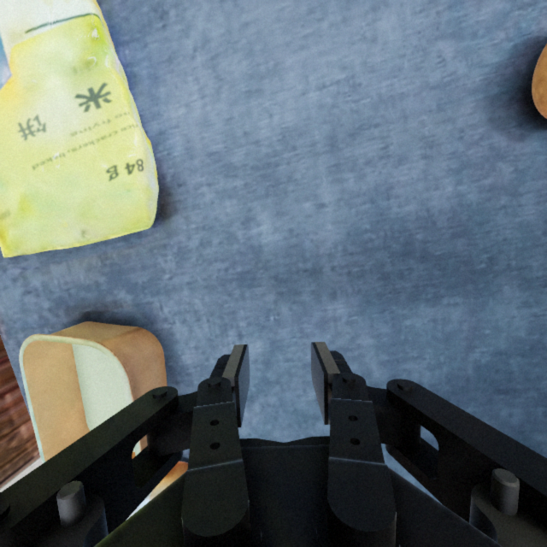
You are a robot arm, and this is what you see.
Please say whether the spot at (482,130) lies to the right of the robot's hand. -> yep
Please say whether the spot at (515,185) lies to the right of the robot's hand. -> yep
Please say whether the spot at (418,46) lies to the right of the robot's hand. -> yep
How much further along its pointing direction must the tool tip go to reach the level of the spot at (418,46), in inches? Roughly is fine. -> 3 in
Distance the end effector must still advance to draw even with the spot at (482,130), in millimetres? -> 62 mm
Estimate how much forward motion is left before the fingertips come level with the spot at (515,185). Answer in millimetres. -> 59 mm
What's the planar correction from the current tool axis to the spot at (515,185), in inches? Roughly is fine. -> right: 6 in, up: 4 in
